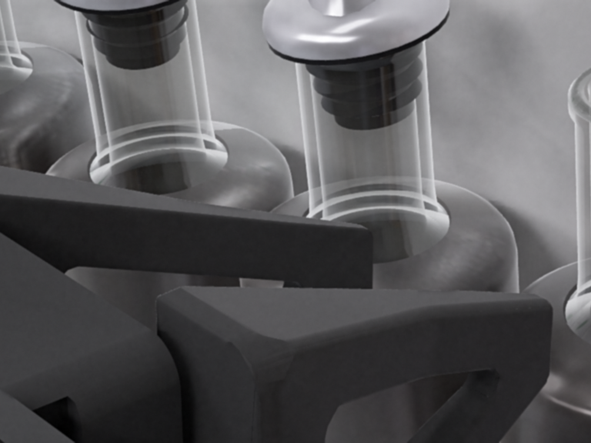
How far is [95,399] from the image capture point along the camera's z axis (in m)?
0.23

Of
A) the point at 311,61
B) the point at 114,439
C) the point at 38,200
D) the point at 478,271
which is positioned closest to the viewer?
the point at 114,439

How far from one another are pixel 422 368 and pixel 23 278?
56mm

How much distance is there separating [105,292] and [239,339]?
16.2 centimetres

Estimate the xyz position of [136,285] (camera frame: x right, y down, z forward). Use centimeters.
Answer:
(-3.1, 1.3, 38.3)

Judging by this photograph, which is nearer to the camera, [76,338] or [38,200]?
[76,338]

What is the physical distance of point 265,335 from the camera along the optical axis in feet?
0.75

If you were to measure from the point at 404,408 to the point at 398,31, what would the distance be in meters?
0.07

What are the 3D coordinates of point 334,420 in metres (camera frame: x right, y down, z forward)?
(0.007, 0.037, 0.363)

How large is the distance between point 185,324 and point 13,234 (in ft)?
0.17

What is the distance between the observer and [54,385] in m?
0.23

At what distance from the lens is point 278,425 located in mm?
229

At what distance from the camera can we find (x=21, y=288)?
0.25 meters

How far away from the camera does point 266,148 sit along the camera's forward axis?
1.330 ft

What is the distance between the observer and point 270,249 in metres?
0.31

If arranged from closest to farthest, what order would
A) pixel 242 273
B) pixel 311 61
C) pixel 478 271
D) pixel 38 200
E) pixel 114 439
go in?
1. pixel 114 439
2. pixel 38 200
3. pixel 242 273
4. pixel 311 61
5. pixel 478 271

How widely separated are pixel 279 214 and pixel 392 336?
61 millimetres

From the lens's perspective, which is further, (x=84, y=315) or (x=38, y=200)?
(x=38, y=200)

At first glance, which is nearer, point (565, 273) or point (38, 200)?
point (38, 200)

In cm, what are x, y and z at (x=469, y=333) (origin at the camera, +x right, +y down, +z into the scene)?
(2.4, 1.6, 27.3)

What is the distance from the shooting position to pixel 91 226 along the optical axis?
283mm

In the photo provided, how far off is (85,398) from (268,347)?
22mm

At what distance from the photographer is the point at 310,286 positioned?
12.37 inches
